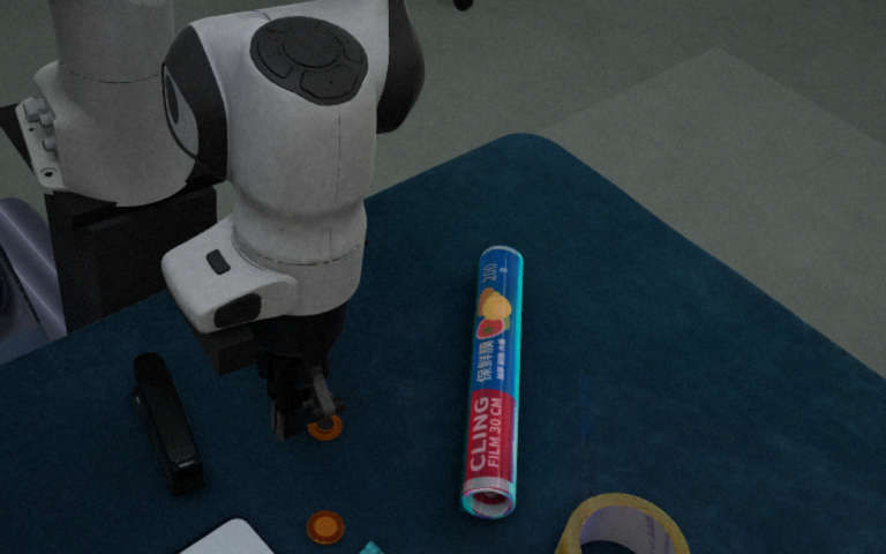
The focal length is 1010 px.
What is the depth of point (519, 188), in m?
1.171
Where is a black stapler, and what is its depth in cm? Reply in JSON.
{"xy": [165, 409], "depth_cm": 81.7}
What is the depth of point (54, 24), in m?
0.932
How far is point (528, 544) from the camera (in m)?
0.834
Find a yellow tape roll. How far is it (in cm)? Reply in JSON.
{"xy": [657, 537], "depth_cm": 81.1}
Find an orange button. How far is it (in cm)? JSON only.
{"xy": [321, 530], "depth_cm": 80.7}
